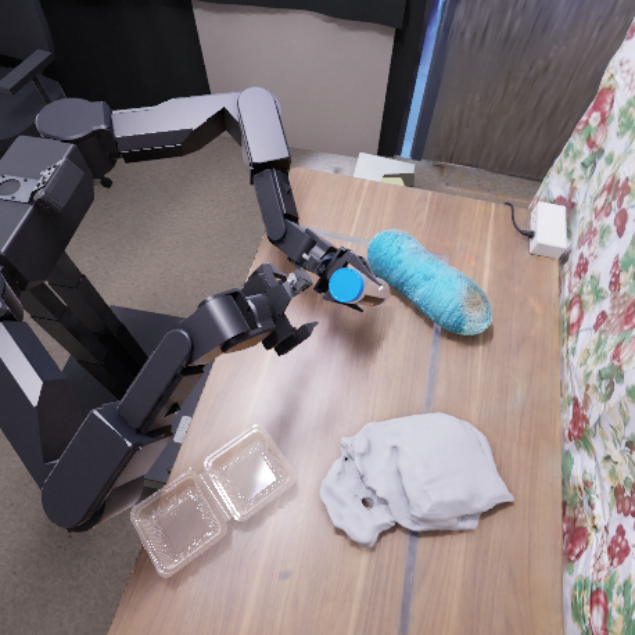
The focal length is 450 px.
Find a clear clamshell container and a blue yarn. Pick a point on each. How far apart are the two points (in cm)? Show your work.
Clear clamshell container: at (257, 458), depth ~ 89.1 cm
Blue yarn: at (429, 282), depth ~ 97.6 cm
Offset in the image plane ~ 50.5 cm
Depth offset = 97.6 - 89.1 = 8.5 cm
Total distance = sqrt(offset in the image plane**2 + depth offset**2) = sqrt(50.5**2 + 8.5**2) = 51.2 cm
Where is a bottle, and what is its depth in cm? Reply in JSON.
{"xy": [373, 291], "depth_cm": 88.1}
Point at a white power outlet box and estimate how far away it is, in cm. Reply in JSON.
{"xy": [541, 229], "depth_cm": 111.1}
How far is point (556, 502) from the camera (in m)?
0.85
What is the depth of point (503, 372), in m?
0.98
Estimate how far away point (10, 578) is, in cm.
156.3
